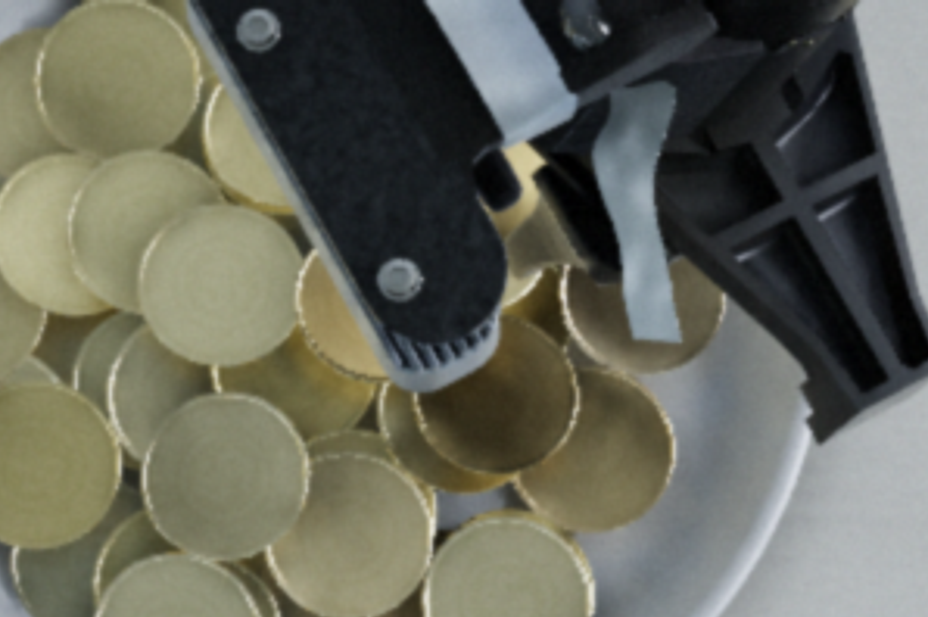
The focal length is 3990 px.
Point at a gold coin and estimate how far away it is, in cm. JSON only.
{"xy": [583, 497], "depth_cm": 79.5}
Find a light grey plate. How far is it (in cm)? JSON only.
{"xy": [727, 431], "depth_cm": 79.7}
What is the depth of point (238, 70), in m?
0.615
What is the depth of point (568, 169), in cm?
67.3
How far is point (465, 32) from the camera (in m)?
0.611
